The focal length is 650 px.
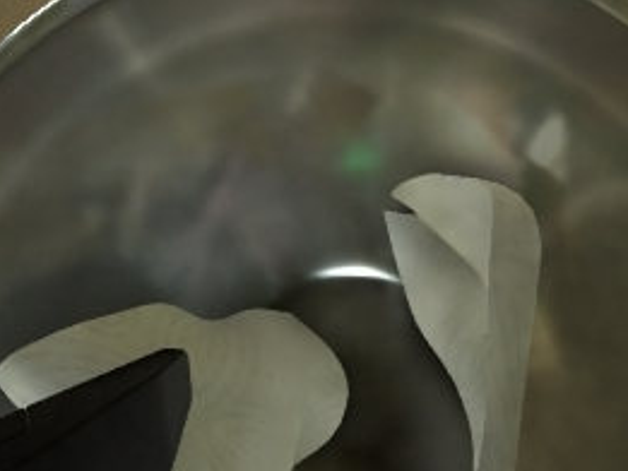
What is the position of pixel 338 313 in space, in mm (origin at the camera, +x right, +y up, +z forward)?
(8, -27, 225)

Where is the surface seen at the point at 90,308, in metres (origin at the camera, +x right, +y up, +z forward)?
(-0.071, -0.022, 0.198)

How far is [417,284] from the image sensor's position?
0.199 meters

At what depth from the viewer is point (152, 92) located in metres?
0.171

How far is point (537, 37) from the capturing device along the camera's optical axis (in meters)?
0.142

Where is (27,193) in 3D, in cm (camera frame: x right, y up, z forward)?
(-7.6, 1.2, 16.3)

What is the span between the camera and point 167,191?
7.91 inches

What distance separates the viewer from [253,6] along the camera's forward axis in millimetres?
154

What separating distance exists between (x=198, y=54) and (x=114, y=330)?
2.99 inches

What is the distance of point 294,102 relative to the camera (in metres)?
0.191

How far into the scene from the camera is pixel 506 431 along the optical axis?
109 millimetres

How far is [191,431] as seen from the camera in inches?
5.87

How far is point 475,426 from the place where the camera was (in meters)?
0.206

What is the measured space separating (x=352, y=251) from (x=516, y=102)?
8.2 centimetres
